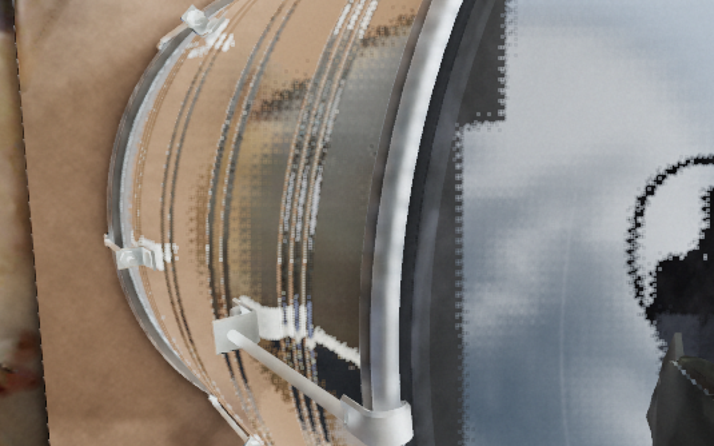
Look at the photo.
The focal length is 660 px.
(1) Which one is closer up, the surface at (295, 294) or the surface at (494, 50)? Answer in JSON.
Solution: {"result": "surface at (494, 50)"}
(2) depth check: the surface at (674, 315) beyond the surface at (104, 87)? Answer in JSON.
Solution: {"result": false}
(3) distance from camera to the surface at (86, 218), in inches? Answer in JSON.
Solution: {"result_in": 21.7}
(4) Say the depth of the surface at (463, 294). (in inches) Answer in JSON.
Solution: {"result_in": 7.2}
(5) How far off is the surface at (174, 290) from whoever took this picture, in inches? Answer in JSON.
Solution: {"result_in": 16.3}
